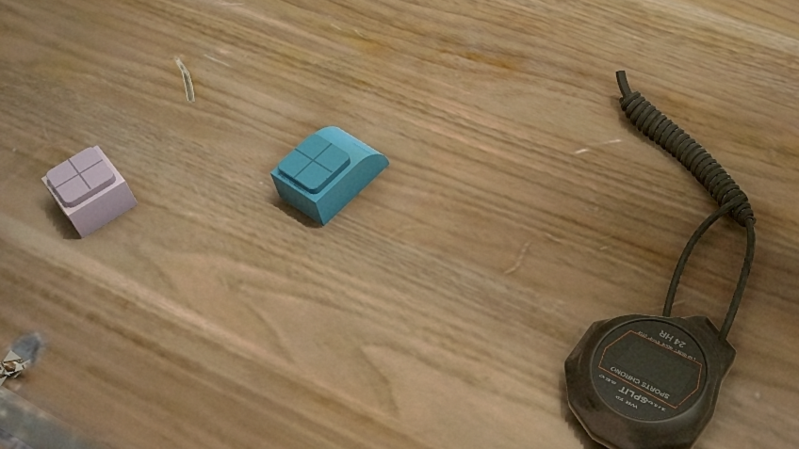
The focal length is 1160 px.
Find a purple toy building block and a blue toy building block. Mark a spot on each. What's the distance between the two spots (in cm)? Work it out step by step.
Purple toy building block: at (93, 187), depth ~ 56.2 cm
Blue toy building block: at (310, 188), depth ~ 54.7 cm
Offset in the image plane ~ 10.7 cm
Depth offset = 56.2 - 54.7 = 1.5 cm
Straight-line distance = sqrt(offset in the image plane**2 + depth offset**2) = sqrt(10.7**2 + 1.5**2) = 10.8 cm
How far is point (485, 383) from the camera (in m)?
0.50
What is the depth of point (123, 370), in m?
0.52
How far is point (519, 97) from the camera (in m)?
0.60
